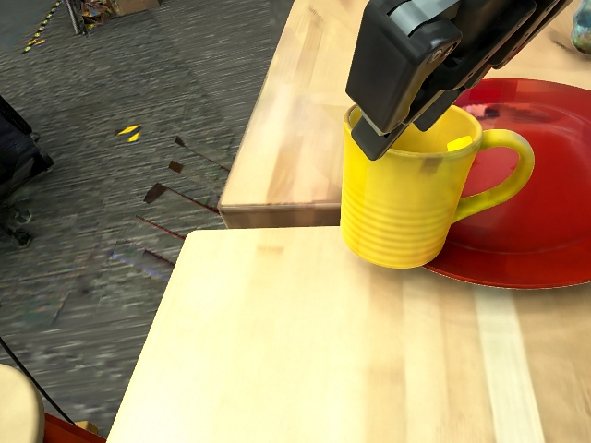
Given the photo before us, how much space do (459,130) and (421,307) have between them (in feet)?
0.435

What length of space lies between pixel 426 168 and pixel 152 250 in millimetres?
1671

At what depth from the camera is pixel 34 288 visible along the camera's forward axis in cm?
178.8

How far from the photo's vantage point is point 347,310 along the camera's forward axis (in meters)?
0.344

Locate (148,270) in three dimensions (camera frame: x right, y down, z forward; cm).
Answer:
(-57.5, 19.3, 172.1)

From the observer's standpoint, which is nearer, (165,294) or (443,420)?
(443,420)

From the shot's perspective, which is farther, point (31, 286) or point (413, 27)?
point (31, 286)

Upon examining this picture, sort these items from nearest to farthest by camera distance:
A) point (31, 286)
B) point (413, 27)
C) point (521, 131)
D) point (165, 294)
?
point (413, 27) → point (165, 294) → point (521, 131) → point (31, 286)

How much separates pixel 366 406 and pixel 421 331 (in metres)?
0.068

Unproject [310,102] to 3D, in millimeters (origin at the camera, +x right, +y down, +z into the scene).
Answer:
(19, -149, 555)

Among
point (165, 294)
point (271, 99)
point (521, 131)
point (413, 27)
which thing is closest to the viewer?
point (413, 27)

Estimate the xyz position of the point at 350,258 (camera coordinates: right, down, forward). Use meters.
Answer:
(0.047, 0.032, 0.378)

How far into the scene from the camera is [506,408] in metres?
0.275

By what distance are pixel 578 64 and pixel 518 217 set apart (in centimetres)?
25.5

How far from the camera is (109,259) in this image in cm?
180.8

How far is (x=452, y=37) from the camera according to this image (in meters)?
0.143

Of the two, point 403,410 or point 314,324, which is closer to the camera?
point 403,410

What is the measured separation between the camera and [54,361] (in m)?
1.529

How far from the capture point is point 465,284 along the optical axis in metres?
0.339

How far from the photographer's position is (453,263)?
32.6 centimetres

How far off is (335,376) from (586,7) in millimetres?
460

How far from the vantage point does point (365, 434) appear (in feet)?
0.922

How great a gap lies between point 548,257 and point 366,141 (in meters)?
0.177
